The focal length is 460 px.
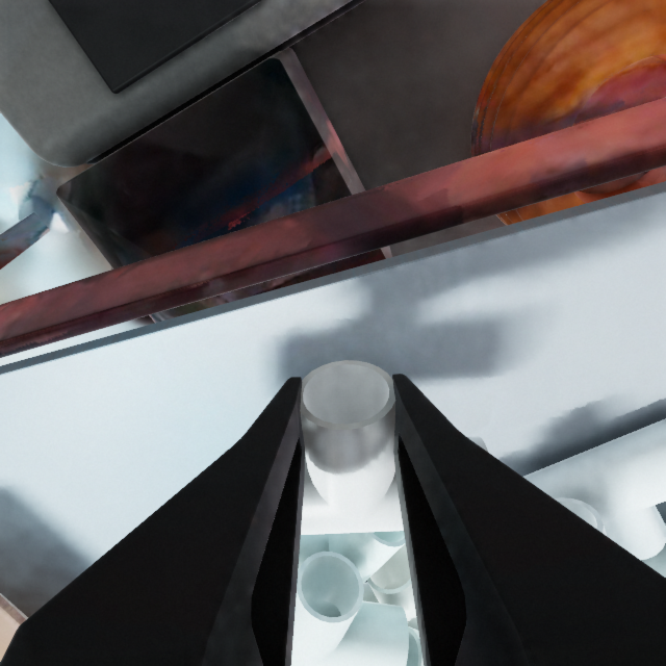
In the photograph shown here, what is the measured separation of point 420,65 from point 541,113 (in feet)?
0.684

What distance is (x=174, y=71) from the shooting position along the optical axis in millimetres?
474

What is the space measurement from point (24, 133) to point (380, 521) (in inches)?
23.13

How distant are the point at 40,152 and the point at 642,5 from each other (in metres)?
0.656

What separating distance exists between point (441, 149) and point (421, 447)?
2.320 ft

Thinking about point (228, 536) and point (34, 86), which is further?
point (34, 86)

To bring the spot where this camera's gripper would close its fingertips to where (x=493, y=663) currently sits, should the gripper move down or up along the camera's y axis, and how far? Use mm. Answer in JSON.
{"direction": "down", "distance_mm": 20}

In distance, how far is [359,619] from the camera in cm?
17.6

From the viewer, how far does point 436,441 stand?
7.7 centimetres

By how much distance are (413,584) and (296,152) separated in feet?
1.451

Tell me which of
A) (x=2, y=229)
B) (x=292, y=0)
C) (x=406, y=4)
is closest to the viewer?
(x=292, y=0)

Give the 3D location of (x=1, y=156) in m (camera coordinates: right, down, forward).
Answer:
(-0.502, -0.267, 0.702)

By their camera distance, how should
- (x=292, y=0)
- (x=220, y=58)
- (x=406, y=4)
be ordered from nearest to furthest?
1. (x=292, y=0)
2. (x=220, y=58)
3. (x=406, y=4)

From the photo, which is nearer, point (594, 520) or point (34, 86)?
point (594, 520)

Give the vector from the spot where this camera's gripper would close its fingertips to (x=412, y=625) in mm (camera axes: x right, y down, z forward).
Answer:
(32, 114, 88)

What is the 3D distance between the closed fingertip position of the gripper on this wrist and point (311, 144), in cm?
42.3

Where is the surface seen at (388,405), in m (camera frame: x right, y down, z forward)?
(0.013, 0.016, 0.105)

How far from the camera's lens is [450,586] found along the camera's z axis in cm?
9.0

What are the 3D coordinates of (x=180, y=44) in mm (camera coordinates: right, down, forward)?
(-149, -282, 453)

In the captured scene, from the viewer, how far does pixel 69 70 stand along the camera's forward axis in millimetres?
470

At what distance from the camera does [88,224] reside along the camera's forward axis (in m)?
0.515

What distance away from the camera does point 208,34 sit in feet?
1.482

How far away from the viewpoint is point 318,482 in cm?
11.6

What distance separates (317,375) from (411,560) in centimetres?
4.7

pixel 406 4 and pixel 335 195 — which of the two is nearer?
pixel 335 195

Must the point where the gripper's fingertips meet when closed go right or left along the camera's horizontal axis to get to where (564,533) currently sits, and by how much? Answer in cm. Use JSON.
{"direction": "right", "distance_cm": 2.3}

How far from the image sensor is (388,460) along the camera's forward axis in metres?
0.113
